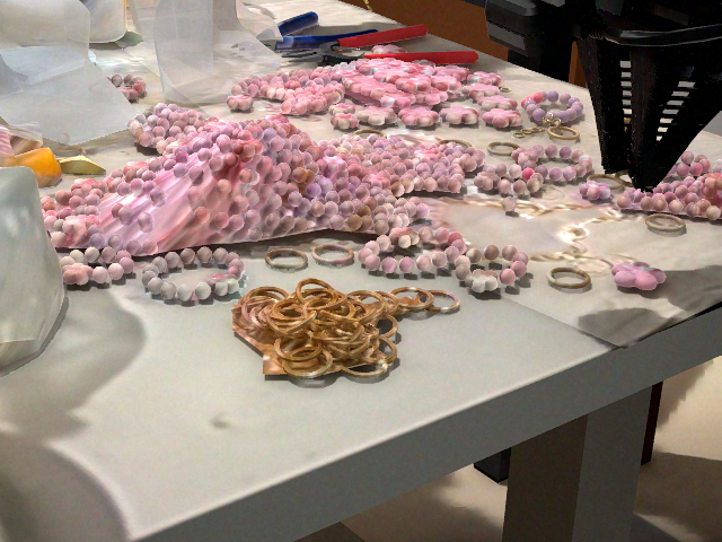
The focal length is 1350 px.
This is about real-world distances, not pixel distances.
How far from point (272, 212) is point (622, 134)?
0.632 ft

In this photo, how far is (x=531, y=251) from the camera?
0.737 metres

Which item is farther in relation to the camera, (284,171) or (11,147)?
(11,147)

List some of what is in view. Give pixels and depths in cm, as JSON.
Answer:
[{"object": "large pink flower bead", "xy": [450, 114], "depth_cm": 92.1}, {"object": "pinkish-beige ring", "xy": [322, 261], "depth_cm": 71.4}, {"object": "red handled pliers", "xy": [311, 57], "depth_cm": 103.5}]

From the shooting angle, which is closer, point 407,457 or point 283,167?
point 407,457

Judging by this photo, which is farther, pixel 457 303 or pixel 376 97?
pixel 376 97

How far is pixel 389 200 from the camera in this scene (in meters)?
0.773

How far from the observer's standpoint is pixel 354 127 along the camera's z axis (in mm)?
907

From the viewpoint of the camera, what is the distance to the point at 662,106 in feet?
2.162

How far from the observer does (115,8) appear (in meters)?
1.072

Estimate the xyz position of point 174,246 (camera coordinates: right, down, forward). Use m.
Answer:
(-0.099, -0.013, 0.720)

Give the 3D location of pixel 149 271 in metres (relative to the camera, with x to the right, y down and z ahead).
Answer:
(-0.106, 0.000, 0.678)

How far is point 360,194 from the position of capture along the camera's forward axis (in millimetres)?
772

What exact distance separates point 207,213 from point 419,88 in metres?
0.286

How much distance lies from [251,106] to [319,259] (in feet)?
0.847

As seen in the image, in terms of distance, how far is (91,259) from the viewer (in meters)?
0.700

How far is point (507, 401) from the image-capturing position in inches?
23.71

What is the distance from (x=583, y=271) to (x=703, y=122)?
0.318 ft
